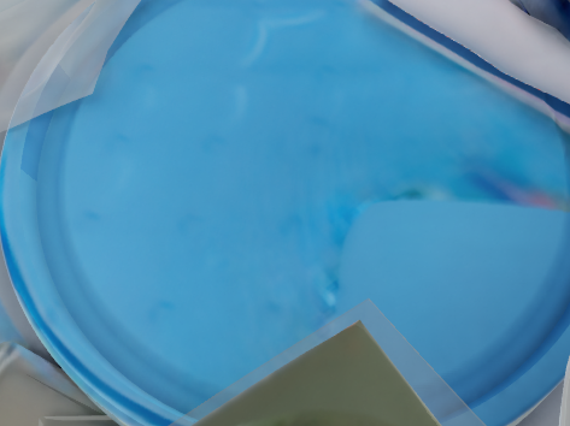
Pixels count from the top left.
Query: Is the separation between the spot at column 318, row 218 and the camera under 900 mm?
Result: yep
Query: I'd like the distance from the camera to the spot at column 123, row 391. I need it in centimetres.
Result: approx. 33.6 cm
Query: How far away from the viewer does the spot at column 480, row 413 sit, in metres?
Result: approx. 0.330 m
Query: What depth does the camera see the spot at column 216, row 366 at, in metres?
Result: approx. 0.349 m
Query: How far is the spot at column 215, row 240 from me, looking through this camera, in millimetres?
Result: approx. 381 mm
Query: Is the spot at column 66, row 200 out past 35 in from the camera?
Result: nope
